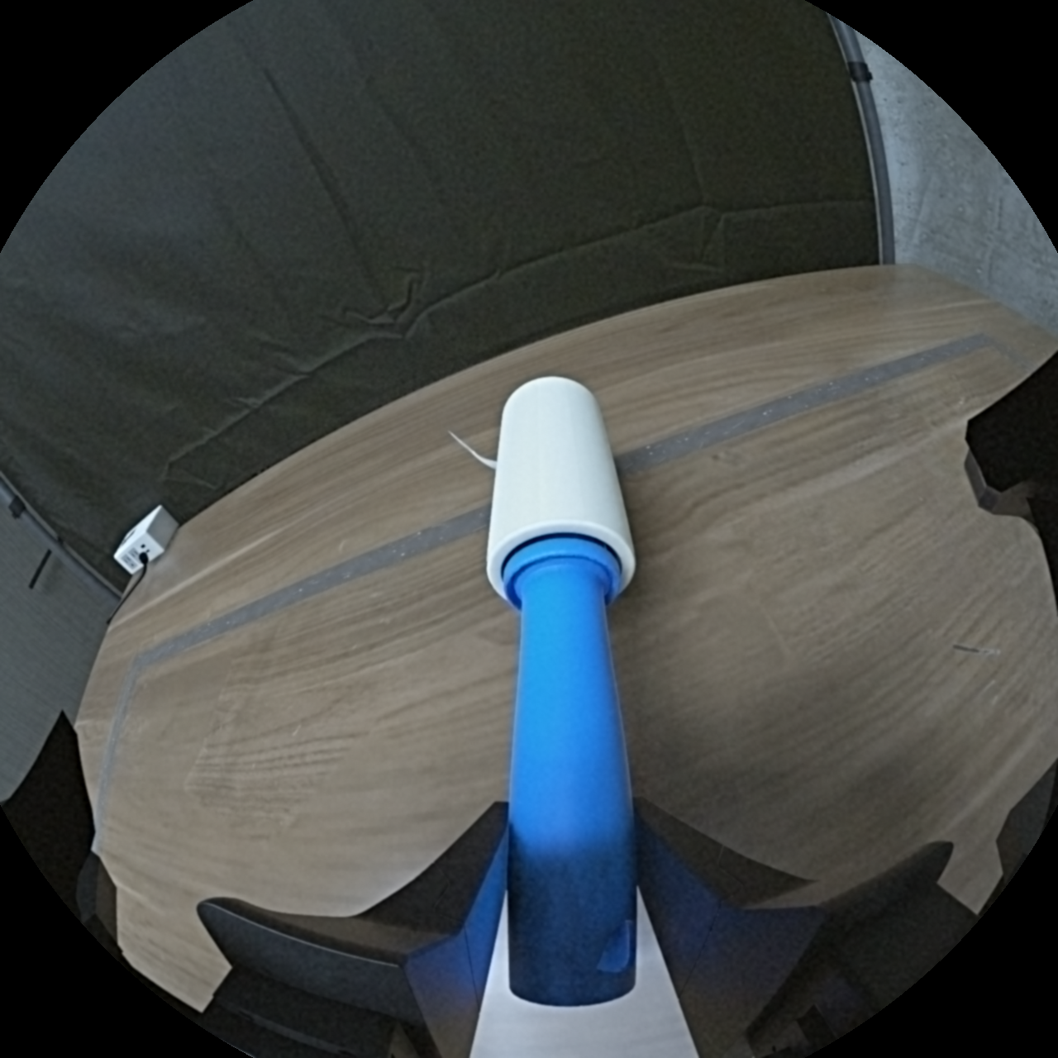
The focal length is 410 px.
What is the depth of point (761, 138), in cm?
29.4
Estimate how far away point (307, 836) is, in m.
0.14
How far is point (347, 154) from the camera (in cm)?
26.6
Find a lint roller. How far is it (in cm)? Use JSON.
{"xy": [561, 921], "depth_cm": 5.5}
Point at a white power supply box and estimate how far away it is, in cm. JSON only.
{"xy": [139, 540], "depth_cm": 43.0}
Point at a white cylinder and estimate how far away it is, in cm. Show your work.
Pixel: (541, 438)
Endpoints: (494, 489), (612, 458)
Size in the image = sqrt((612 - 494)^2 + (489 - 458)^2) = 122 px
True size: about 4.7 cm
Depth = focal length * true size / size in the image = 410 * 4.7 / 122 = 15.8 cm
